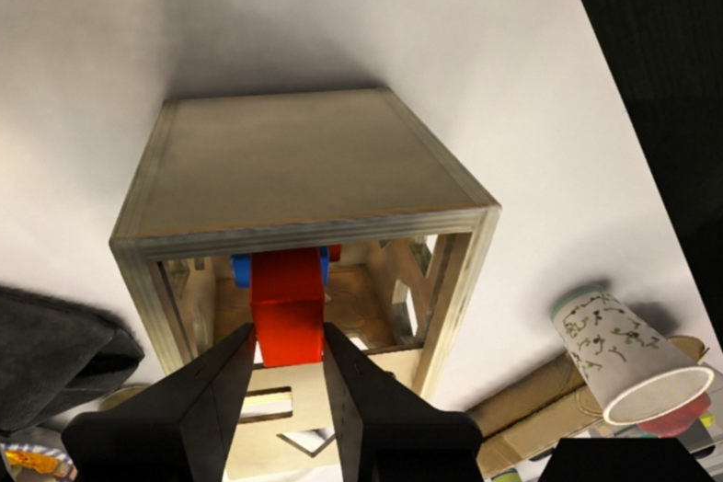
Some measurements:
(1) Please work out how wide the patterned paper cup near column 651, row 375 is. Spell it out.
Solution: eighty millimetres
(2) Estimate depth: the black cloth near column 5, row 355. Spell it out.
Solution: three hundred fourteen millimetres
